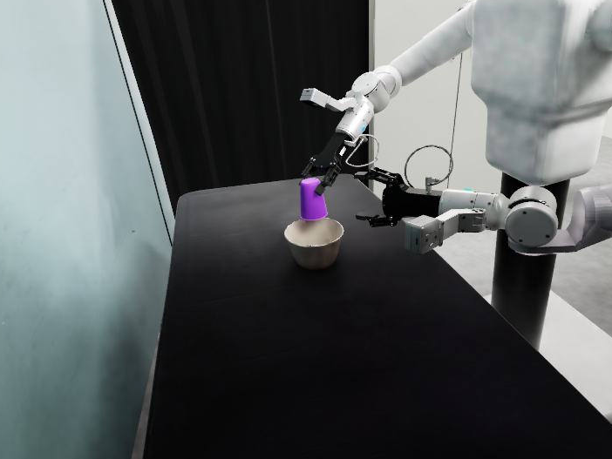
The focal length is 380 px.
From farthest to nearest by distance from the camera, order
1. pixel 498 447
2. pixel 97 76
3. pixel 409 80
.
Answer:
pixel 97 76 > pixel 409 80 > pixel 498 447

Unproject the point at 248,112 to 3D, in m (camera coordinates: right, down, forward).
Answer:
(-0.335, -0.666, 2.100)

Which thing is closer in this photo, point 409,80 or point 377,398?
point 377,398

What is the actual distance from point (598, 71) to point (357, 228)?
55.1 cm

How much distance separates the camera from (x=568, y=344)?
1.189 metres

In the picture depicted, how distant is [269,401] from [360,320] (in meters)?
0.220

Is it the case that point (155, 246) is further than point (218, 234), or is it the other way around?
point (155, 246)

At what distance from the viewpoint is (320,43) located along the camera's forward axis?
1985 mm

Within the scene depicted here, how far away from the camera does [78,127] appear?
3.711 feet

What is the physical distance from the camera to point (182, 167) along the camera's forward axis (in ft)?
7.105

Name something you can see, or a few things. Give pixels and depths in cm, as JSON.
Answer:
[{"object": "purple cup", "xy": [310, 199], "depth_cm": 83.5}]

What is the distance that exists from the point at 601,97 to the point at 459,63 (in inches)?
59.05

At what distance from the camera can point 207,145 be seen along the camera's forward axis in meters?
2.130

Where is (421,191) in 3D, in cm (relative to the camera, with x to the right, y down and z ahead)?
(18.7, -6.5, 63.6)

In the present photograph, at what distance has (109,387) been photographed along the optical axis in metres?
1.119

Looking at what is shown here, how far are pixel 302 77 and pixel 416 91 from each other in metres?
0.620

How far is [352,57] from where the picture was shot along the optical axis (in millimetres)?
2063

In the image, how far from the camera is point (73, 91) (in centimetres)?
113.3
